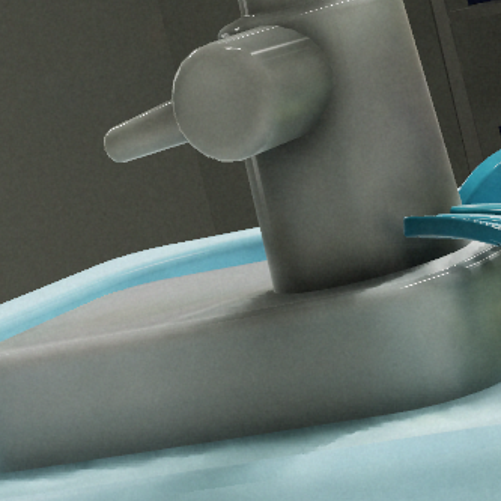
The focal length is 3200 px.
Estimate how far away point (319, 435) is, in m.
0.422
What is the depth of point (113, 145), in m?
0.433
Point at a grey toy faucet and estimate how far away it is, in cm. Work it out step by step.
Position in the image: (277, 71)
Opposite edges: (232, 22), (295, 428)
Size in pixels = sqrt((295 - 232)^2 + (428 - 22)^2) = 411 px
Physical size ≈ 5.5 cm
Distance = focal length * physical size / size in pixels = 3200 * 5.5 / 411 = 42.8 cm
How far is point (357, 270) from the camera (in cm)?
43.3
